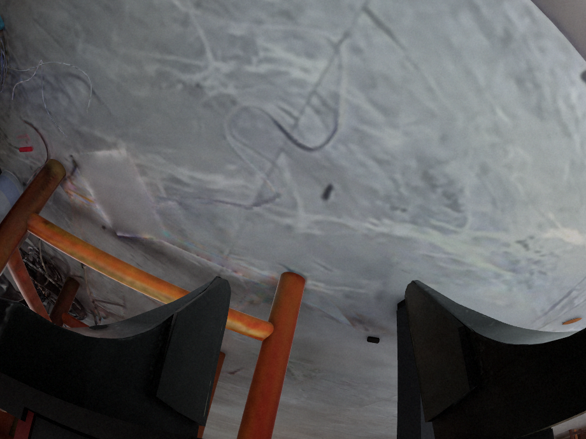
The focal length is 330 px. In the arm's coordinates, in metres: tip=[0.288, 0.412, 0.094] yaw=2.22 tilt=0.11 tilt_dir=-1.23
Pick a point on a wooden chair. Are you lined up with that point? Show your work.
Wooden chair: at (9, 238)
Going straight down, the gripper lands at: (339, 105)
Error right in the image: about -0.372 m
Error up in the image: about -0.085 m
Image right, in the arm's axes = (cos(yaw), sin(yaw)) = (cos(2.22), sin(2.22)) = (-0.605, 0.797)
Image up, in the arm's axes = (-sin(yaw), cos(yaw)) = (-0.797, -0.605)
Move = error right * image right + error up * image up = -0.372 * (-0.605, 0.797) + (-0.085) * (-0.797, -0.605) = (0.293, -0.245) m
Target = tip + move = (0.288, 0.412) + (0.293, -0.245) = (0.581, 0.167) m
Length of the move = sqrt(0.293^2 + (-0.245)^2) = 0.382 m
Lined up (within 0.02 m)? 0.382 >= 0.02, so no
